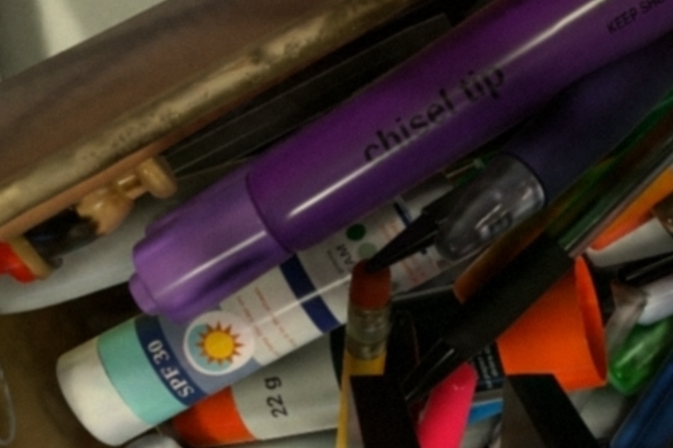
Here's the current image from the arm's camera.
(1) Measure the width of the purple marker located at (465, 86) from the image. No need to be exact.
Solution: 2 centimetres
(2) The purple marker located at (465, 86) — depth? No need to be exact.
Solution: 20 centimetres
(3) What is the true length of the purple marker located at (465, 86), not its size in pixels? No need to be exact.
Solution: 8 centimetres
